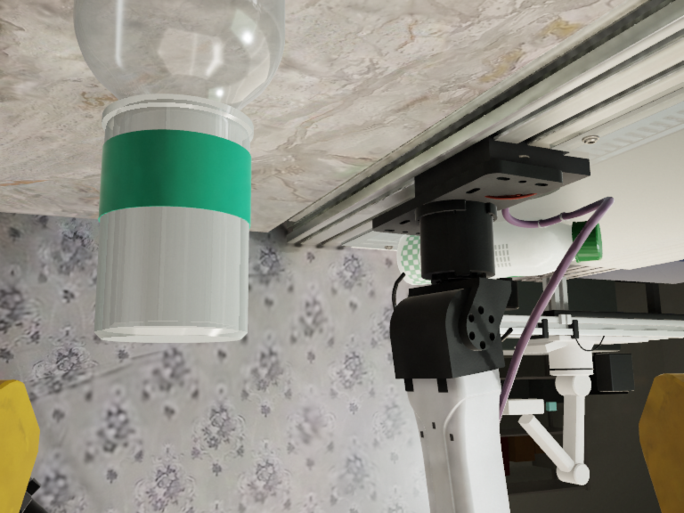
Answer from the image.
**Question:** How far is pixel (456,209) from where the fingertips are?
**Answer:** 449mm

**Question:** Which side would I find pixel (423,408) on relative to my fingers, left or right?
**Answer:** Right

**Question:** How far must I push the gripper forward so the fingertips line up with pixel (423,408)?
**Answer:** 308mm

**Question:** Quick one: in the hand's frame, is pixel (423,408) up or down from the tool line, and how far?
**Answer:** Down by 305mm

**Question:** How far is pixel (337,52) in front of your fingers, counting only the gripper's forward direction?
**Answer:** 276mm

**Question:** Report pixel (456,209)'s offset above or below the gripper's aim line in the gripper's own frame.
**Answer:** Down by 176mm

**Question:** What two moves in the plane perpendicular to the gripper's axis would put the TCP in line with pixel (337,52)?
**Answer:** Left by 1mm, then down by 18mm

